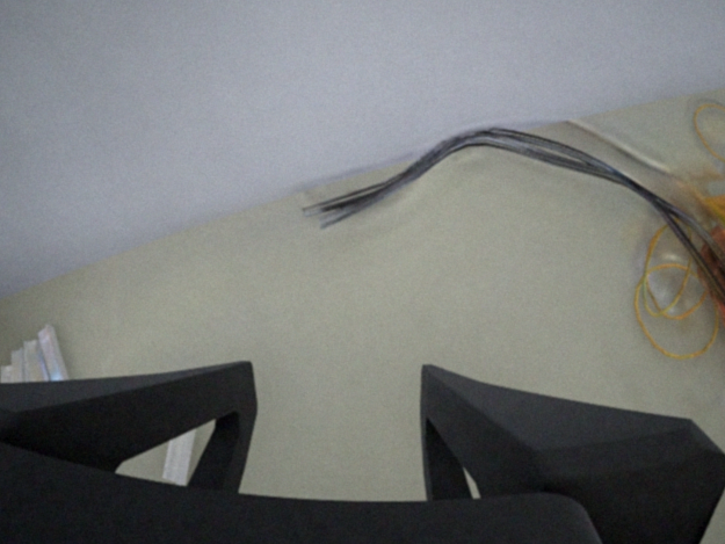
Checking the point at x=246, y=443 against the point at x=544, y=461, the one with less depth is the point at x=544, y=461.
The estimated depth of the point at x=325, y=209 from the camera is 178 millimeters.
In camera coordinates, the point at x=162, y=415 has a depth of 64 millimeters.
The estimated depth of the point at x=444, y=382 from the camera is 75 millimeters.
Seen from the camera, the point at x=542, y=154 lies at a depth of 181 millimeters.
